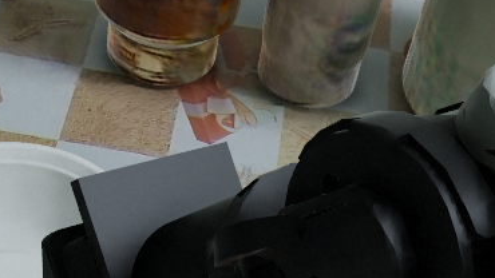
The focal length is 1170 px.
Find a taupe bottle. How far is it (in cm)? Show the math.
Pixel: (301, 67)
Edge pixels: (263, 18), (371, 37)
Size in pixels = sqrt((371 - 263)**2 + (37 - 18)**2) = 110 px
True size ~ 6.6 cm
Depth = focal length * true size / size in pixels = 1170 * 6.6 / 110 = 70.2 cm
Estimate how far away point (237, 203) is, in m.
0.346
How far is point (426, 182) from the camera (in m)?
0.271
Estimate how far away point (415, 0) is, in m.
0.814
